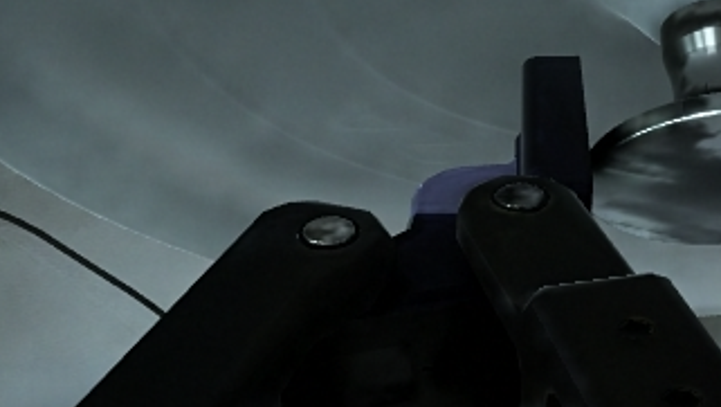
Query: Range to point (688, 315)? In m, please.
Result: 0.098
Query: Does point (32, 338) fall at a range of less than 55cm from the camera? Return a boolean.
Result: false
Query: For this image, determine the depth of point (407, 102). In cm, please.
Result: 20.6
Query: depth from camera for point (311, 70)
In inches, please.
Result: 7.8
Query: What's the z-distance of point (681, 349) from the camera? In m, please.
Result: 0.094
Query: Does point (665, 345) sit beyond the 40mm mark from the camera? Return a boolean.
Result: true
